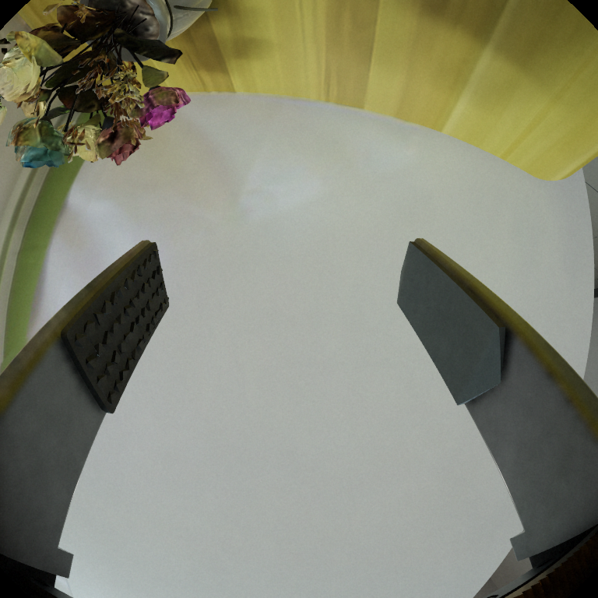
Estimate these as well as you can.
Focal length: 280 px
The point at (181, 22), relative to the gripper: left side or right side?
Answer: Left.
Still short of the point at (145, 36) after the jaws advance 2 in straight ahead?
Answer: Yes.
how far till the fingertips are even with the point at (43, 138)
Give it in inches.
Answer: 2.0 in.
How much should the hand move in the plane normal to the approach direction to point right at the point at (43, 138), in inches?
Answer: 5.4 in to the left / 2.8 in up.
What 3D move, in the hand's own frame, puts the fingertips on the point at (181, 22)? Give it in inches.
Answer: 2.8 in to the left / 5.8 in up / 4.7 in forward.
